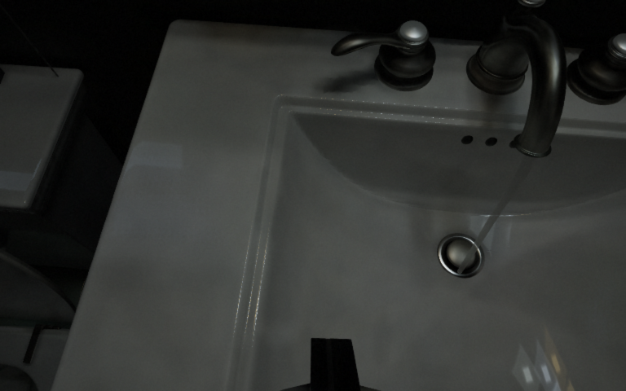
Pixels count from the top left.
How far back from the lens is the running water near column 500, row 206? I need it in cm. 43.3 cm
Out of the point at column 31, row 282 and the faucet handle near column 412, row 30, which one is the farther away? the point at column 31, row 282
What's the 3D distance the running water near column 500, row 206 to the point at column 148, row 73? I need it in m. 0.497 m
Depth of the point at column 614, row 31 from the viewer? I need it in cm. 47.3 cm
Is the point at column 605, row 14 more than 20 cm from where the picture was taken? yes
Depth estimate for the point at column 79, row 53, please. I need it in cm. 60.2 cm
